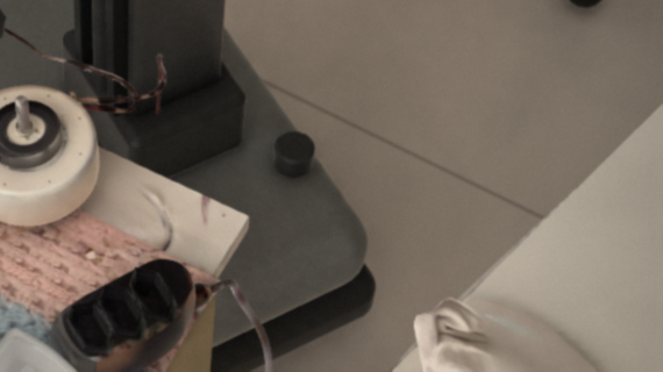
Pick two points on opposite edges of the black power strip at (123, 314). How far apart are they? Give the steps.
Actual size ≈ 5.7 cm
Endpoints: (105, 283), (151, 363)
Size in the image = √((151 - 105)² + (363 - 283)²) = 92 px
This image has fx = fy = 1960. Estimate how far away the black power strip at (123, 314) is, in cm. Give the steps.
Depth = focal length · actual size / size in the image = 1960 · 5.7 / 92 = 121.4 cm
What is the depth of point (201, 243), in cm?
126.3
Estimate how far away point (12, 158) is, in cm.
122.0
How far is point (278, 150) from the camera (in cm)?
193.4
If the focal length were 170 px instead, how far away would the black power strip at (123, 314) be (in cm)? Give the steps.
Depth = focal length · actual size / size in the image = 170 · 5.7 / 92 = 10.5 cm
